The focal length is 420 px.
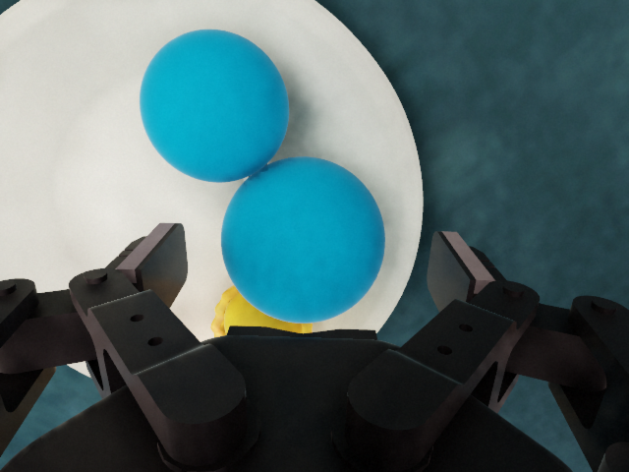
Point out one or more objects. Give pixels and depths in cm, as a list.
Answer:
- small blue ball (190, 117): 12.5 cm
- large blue ball (304, 257): 13.2 cm

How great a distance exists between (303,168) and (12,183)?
12.8 centimetres

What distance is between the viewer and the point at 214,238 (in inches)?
7.68

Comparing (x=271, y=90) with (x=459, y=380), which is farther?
(x=271, y=90)

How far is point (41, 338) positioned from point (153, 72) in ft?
0.27

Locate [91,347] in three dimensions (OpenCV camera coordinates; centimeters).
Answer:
(-5.4, 2.7, 10.3)

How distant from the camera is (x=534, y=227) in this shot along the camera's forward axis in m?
0.20

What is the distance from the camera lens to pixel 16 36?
0.15 m

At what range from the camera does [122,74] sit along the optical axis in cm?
16.6

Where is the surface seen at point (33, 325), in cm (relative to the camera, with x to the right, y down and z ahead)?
(-6.4, 2.0, 9.6)

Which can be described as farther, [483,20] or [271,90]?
[483,20]

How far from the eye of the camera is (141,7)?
0.15 m

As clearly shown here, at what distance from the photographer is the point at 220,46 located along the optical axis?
127 mm

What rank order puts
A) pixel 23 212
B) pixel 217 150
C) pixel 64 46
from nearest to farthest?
pixel 217 150, pixel 64 46, pixel 23 212

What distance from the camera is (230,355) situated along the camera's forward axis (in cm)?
8.0

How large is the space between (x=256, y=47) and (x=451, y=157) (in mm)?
94

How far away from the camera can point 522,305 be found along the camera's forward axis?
0.10m

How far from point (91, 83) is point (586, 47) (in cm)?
19.4
